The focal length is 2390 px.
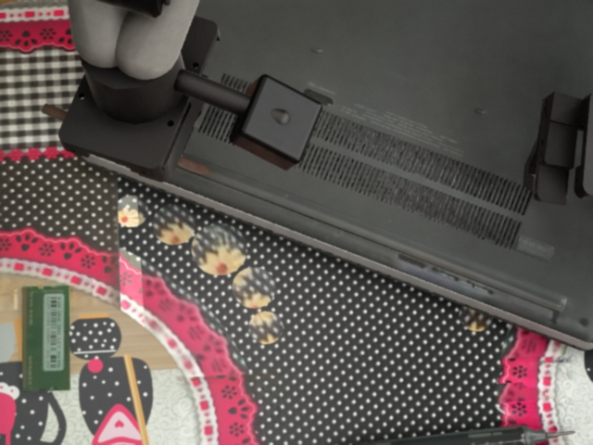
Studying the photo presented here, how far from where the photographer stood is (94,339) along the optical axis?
151.7cm

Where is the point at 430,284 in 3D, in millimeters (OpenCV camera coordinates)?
(85, 39, 1520)

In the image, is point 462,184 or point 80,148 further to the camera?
point 462,184

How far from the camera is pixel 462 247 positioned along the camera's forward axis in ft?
4.99

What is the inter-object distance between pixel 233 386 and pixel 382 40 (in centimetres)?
25.1

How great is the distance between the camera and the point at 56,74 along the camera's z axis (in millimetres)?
1580

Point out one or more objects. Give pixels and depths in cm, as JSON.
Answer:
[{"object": "grey laptop", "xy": [315, 243], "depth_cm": 153.1}, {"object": "green memory module", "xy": [43, 340], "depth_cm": 151.3}]

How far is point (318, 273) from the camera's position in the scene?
153.9 centimetres

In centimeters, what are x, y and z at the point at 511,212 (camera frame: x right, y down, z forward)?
(13.8, -0.6, 153.1)

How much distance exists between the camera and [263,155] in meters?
1.39

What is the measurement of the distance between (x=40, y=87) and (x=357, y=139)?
214mm

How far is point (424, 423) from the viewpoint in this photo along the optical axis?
1506mm

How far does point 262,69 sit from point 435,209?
0.15 meters

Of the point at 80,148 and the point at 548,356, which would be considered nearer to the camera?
the point at 80,148

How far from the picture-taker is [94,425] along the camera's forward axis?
1.50 m

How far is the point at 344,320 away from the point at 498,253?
107mm

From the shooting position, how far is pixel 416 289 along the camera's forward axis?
153.8 cm
